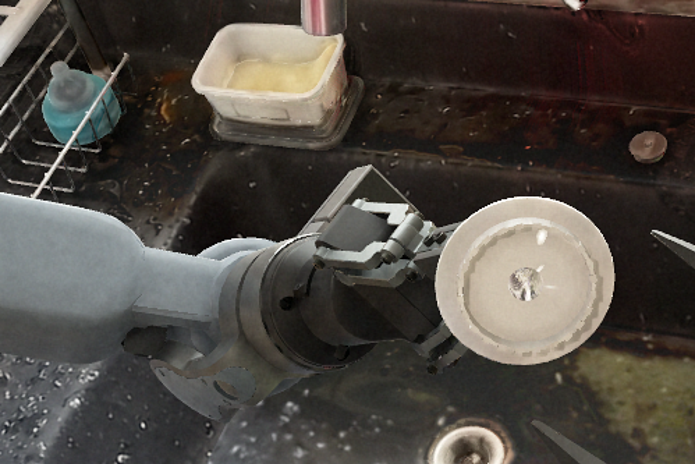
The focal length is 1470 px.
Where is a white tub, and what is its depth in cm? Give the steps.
Location: (266, 67)
Endpoints: (196, 70), (348, 84)
Span in pixels = sqrt((348 - 196)^2 + (84 - 70)^2) = 153 px
Actual span ≈ 11.9 cm
Depth = focal length * actual span / span in pixels = 1470 * 11.9 / 153 = 114.3 cm
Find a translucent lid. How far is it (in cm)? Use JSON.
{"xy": [259, 135], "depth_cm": 116.2}
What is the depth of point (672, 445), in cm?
104.7
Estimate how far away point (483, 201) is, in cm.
111.7
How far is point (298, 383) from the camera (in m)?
1.146
